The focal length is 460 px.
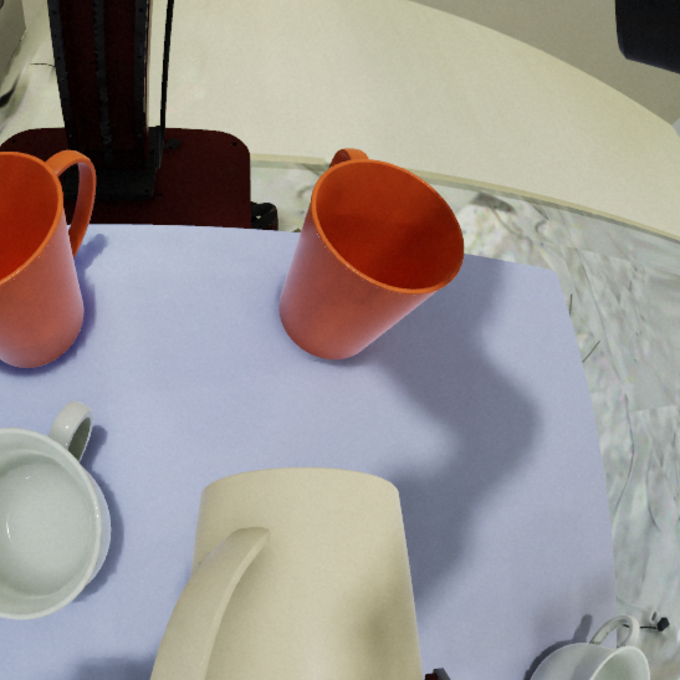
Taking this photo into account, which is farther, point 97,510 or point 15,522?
point 15,522

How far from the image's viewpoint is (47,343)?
217 millimetres

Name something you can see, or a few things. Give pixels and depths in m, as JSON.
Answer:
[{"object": "cream mug", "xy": [289, 583], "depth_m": 0.103}, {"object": "orange mug", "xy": [364, 246], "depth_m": 0.297}]

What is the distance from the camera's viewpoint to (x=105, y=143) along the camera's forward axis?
2.192 ft

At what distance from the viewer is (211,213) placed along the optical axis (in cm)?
79.9

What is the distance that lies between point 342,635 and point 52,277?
0.187 m

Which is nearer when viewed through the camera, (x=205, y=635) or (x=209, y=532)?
(x=205, y=635)

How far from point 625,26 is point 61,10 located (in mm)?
659

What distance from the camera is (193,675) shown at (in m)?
0.067

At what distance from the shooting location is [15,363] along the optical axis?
0.729ft

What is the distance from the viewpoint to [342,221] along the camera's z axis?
0.277 metres

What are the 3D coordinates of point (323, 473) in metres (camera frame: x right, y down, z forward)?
(-0.004, 0.037, 0.124)

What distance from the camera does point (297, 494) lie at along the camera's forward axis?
0.119 meters

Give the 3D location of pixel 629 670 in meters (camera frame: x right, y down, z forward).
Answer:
(0.218, 0.227, 0.227)

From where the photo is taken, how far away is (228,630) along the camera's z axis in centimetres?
9.8

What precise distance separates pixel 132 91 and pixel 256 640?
0.769 m

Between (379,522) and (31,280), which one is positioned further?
(31,280)

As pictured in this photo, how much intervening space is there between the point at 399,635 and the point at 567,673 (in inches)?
8.96
